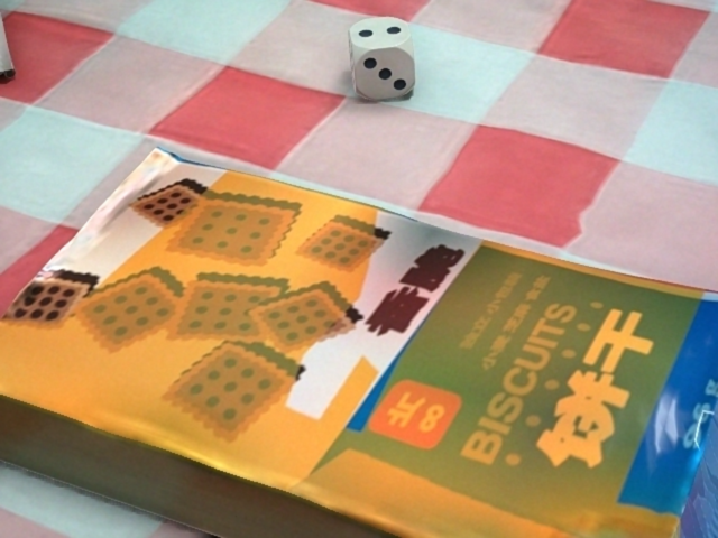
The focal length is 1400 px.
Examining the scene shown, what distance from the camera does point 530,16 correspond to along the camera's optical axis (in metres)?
0.422

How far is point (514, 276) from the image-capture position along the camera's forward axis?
29.7 centimetres

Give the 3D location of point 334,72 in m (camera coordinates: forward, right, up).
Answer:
(0.403, -0.007, 0.057)

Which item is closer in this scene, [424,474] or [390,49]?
[424,474]

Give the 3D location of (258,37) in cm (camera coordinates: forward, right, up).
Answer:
(42.2, -3.0, 7.0)

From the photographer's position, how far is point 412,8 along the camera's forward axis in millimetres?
428

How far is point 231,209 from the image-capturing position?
1.053 feet

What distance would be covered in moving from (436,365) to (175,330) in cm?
5.5

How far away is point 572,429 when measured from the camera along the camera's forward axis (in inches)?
10.31

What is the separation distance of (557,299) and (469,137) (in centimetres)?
9.6

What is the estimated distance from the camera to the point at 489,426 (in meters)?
0.264

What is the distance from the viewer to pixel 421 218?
351mm

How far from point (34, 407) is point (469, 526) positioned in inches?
3.60

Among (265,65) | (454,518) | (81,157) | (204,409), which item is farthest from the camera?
(265,65)

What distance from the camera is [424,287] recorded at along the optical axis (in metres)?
0.296

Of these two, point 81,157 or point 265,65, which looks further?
point 265,65

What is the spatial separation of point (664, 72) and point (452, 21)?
2.67 inches

